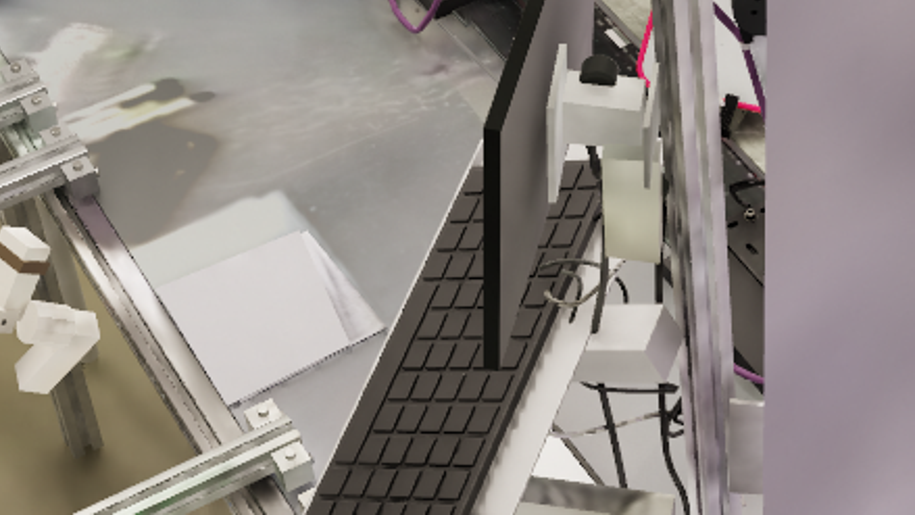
The white paper near (267, 290) has a depth from the camera of 2.5 metres.
